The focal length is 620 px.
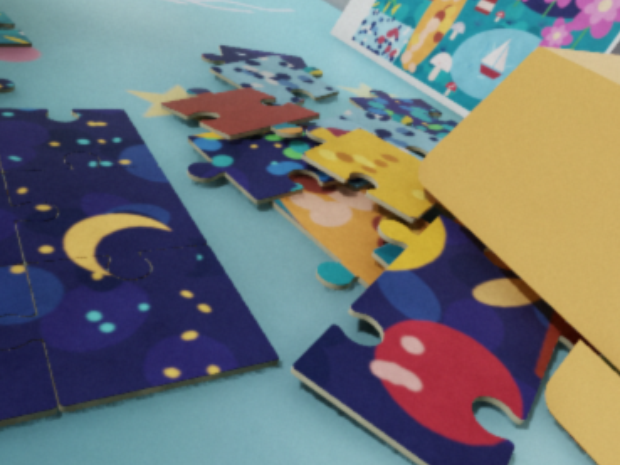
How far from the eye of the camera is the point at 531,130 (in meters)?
0.189

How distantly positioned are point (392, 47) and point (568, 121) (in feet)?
0.645

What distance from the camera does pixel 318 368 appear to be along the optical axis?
0.132 meters

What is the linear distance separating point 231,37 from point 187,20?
32mm

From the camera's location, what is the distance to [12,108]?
0.215 meters

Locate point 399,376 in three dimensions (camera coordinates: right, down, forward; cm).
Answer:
(1.9, 3.1, 13.7)

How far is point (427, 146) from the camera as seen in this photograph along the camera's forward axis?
0.259 metres

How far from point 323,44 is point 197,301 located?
0.892ft

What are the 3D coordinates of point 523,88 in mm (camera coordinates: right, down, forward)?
(68, -47, 199)

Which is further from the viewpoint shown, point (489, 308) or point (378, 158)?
point (378, 158)

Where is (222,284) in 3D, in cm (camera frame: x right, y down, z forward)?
(-2.2, 1.3, 15.4)

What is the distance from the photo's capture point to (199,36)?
13.30 inches

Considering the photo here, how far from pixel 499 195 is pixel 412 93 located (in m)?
0.163

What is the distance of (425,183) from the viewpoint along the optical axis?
0.671ft

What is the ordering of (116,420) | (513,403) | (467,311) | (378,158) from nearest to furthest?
1. (116,420)
2. (513,403)
3. (467,311)
4. (378,158)

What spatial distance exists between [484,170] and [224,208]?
0.267 ft

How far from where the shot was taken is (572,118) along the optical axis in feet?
0.600

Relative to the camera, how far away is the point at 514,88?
20.1 cm

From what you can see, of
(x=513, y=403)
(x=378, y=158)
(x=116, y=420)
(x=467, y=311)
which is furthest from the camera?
(x=378, y=158)

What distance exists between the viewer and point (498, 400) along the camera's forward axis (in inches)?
5.51

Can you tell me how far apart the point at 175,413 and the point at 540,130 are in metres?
0.134

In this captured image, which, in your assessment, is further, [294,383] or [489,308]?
[489,308]
